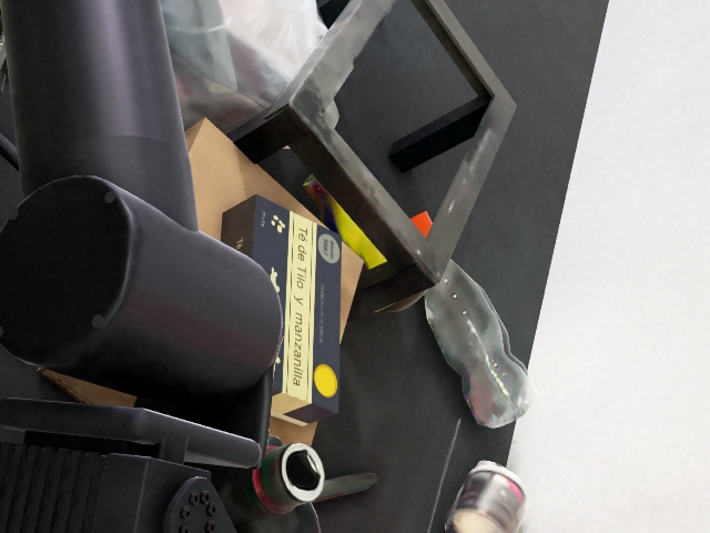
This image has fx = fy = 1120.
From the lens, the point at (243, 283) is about 0.49 m away.
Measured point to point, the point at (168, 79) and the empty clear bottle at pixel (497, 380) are 0.68 m apart.
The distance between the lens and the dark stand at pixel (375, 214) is 0.92 m.
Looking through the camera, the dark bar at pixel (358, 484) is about 0.98 m away.
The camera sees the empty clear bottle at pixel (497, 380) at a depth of 1.12 m.
